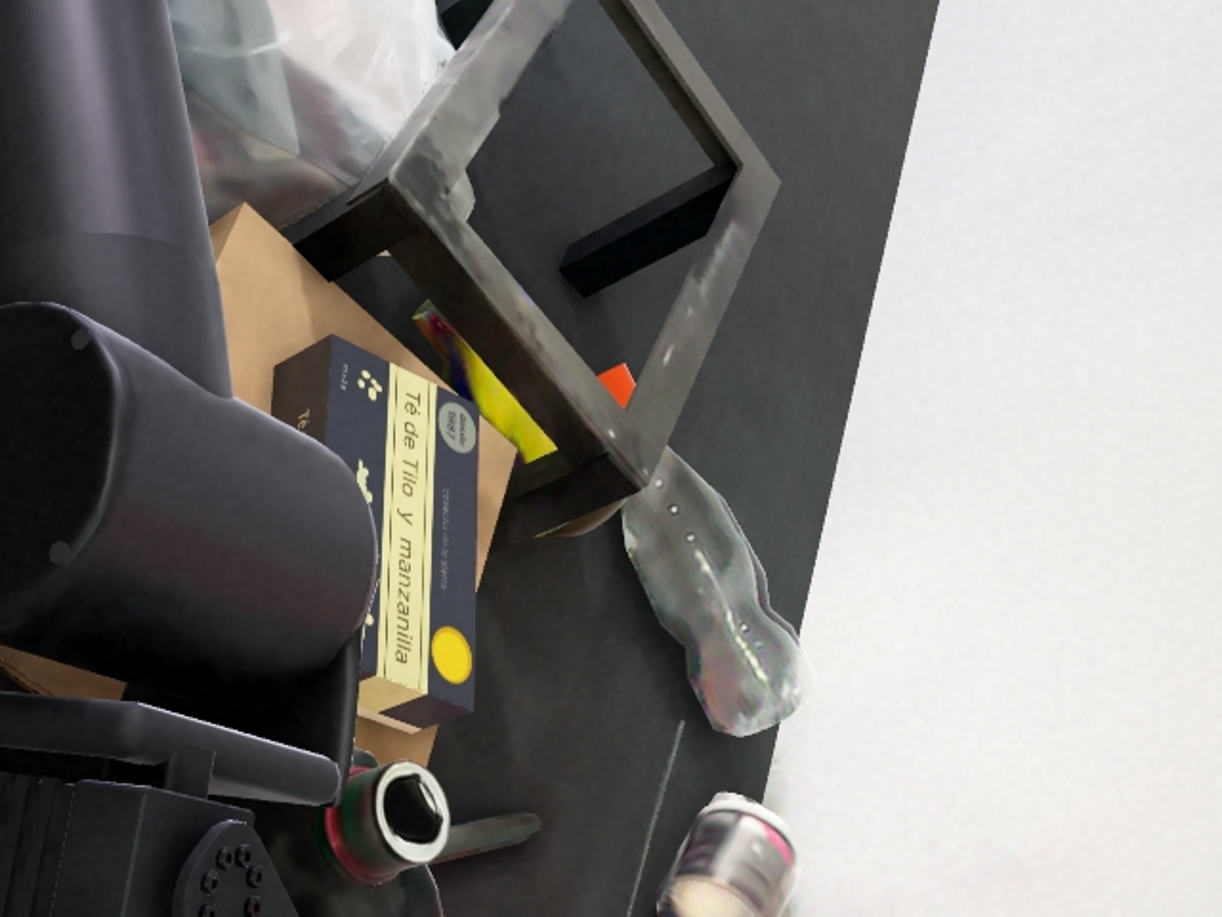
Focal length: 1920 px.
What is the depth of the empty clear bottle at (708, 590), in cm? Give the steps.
Actual span ≈ 6.8 cm
Opposite edges: (657, 616), (759, 565)
Span in the image = √((759 - 657)² + (616 - 565)²) = 114 px
Distance = focal length · actual span / span in the image = 1920 · 6.8 / 114 = 114.5 cm
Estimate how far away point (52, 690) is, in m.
0.82
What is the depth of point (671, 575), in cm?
112.3
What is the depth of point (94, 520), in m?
0.42
